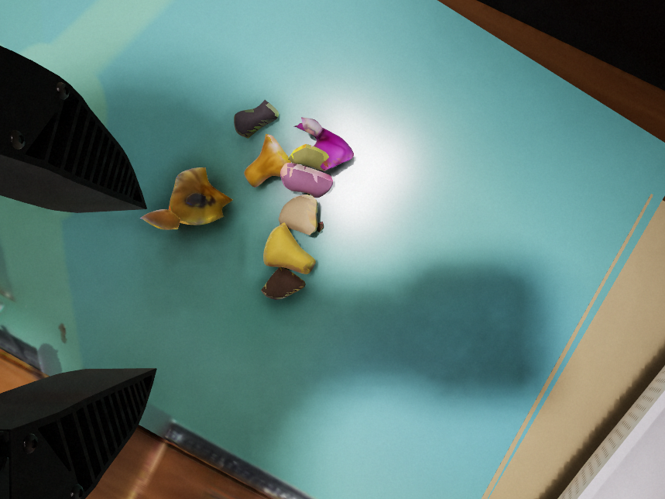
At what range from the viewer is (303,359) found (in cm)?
23.7

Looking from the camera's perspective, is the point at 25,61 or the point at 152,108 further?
the point at 152,108

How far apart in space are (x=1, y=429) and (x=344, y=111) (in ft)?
0.551

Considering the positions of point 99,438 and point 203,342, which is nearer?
point 99,438

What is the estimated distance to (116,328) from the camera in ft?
0.806

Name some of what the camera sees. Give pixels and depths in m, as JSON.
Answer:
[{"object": "yellow flared scrap", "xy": [296, 260], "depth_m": 0.225}, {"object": "magenta bloom", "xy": [328, 144], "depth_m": 0.225}, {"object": "orange flared scrap", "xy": [267, 168], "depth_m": 0.227}, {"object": "yellow-orange fragment", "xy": [192, 197], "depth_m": 0.230}, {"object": "purple rounded chunk", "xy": [305, 184], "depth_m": 0.227}]

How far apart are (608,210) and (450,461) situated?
0.394 ft

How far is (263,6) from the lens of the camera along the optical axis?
0.238m

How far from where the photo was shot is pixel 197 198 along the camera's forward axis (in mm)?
229

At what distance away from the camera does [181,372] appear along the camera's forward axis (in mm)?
243

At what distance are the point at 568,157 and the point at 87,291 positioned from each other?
0.208m

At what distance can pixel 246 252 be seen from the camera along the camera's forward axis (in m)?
0.239

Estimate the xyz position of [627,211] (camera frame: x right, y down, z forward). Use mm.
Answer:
(117, -15, 222)

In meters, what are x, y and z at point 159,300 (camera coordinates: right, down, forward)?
(-0.073, 0.022, 0.244)

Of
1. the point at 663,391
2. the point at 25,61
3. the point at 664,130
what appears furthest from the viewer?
the point at 664,130

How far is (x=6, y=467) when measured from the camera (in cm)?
10.9

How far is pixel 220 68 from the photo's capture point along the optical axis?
240 mm

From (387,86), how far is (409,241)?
0.064m
